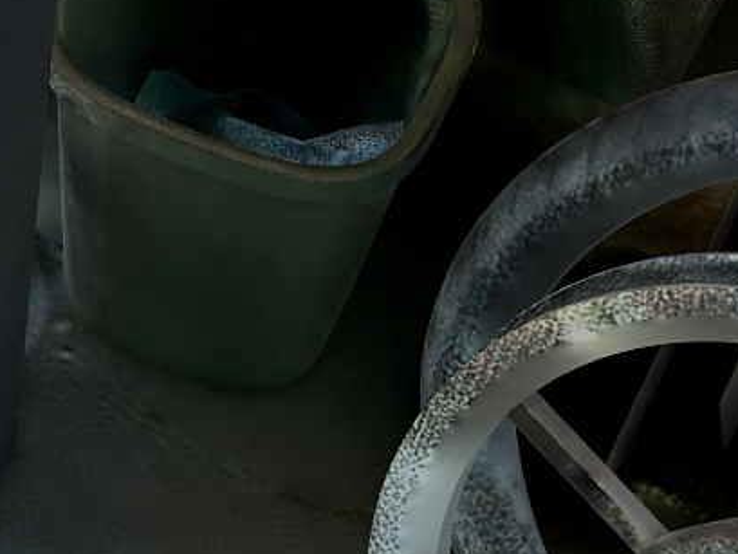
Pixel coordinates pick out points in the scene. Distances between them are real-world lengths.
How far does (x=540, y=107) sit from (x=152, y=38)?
37.4 cm

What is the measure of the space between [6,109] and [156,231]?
0.885 feet

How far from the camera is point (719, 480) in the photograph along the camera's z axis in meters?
1.292

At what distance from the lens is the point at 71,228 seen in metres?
1.327

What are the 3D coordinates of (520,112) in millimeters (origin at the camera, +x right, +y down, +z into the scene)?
(126, -137, 1621)

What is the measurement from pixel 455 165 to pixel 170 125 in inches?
17.19

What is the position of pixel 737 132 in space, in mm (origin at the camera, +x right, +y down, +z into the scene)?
(191, -75, 1010)

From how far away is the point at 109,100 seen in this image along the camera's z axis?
3.868 ft

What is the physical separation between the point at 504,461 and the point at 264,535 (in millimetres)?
195

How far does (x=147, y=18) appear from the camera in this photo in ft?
4.561

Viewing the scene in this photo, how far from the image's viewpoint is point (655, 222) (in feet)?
5.148

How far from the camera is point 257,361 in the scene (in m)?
1.355

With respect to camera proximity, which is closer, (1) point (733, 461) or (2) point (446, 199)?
(1) point (733, 461)

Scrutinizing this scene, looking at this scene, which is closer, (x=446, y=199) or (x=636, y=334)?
(x=636, y=334)

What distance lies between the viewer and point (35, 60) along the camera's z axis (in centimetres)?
101.8

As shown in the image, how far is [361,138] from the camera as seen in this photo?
4.506ft

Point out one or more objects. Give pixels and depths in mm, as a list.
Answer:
- green plastic bin (295, 100): 1445 mm
